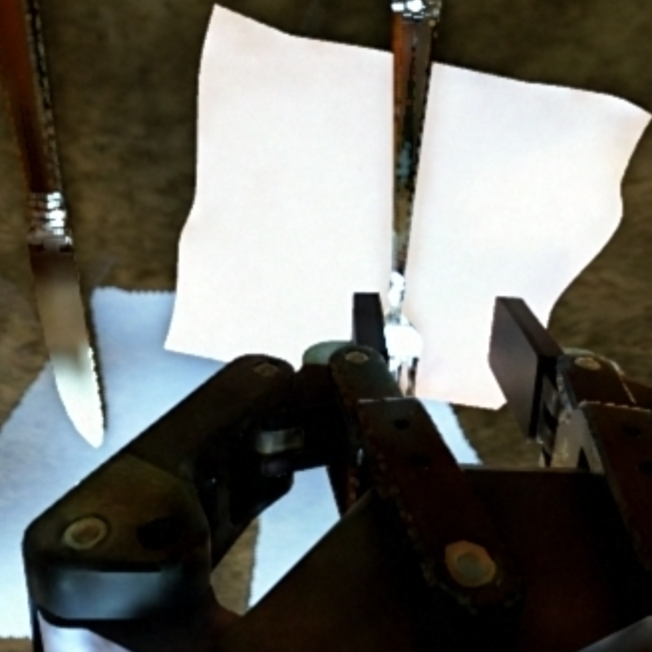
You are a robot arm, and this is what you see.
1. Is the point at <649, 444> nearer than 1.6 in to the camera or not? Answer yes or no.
no
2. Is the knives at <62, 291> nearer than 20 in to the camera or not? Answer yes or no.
yes
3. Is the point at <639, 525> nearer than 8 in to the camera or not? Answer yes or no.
yes
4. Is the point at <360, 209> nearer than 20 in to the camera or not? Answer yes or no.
yes
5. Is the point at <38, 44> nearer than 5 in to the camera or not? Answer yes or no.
no
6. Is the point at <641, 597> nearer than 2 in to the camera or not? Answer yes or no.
no
